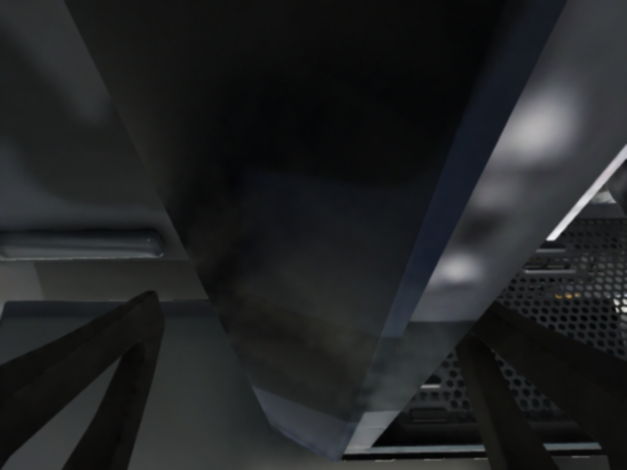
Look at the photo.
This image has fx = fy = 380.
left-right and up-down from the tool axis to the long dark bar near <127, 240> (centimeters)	left by 17 and down by 11
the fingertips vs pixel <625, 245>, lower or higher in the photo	lower
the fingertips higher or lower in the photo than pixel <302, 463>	higher
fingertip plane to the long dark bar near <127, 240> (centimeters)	21
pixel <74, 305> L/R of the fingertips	left
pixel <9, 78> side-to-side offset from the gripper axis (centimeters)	left by 18
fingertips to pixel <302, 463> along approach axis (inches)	3
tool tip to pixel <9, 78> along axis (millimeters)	169
